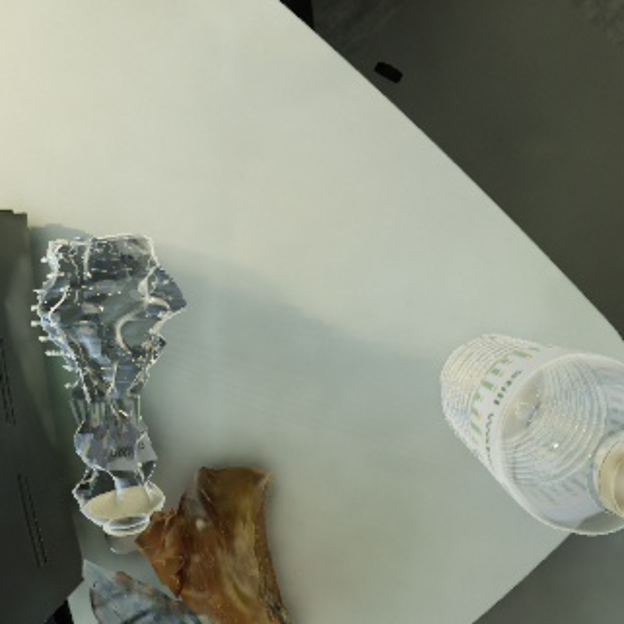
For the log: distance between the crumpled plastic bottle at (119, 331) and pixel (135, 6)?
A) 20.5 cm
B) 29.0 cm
A
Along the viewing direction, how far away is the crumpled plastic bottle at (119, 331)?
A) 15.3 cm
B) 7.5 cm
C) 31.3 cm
C
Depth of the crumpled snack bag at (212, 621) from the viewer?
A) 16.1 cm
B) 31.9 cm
B
